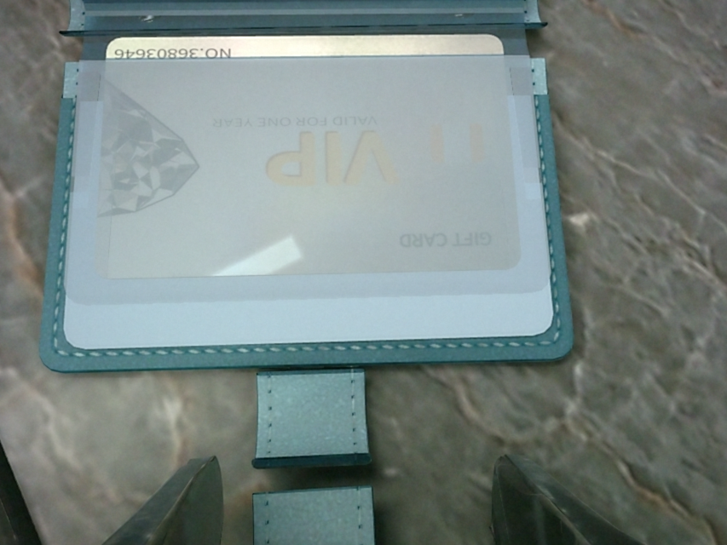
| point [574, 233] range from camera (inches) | 7.1 |
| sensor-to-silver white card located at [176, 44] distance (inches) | 7.3 |
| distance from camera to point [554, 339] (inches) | 6.7 |
